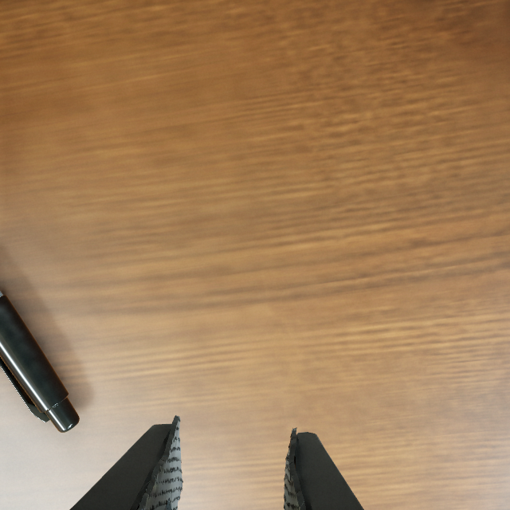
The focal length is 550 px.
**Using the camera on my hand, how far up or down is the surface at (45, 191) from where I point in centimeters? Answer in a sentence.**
That's 1.4 cm up, gripper frame.

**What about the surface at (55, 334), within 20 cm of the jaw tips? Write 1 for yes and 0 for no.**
1

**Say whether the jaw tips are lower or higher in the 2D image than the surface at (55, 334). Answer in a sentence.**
The jaw tips are lower in the 2D image.

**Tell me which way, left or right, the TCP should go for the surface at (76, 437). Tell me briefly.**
Hmm, left.

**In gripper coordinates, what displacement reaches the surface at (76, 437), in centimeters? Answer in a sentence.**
Move the gripper 6.8 cm left, 7.6 cm down and 8.5 cm forward.

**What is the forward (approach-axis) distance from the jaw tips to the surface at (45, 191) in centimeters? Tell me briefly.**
Roughly 10.8 cm ahead of the tips.

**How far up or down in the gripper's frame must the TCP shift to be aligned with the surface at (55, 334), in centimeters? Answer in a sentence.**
The TCP, moving up or down in the gripper's own frame to center on the surface at (55, 334), needs to go 3.7 cm down.

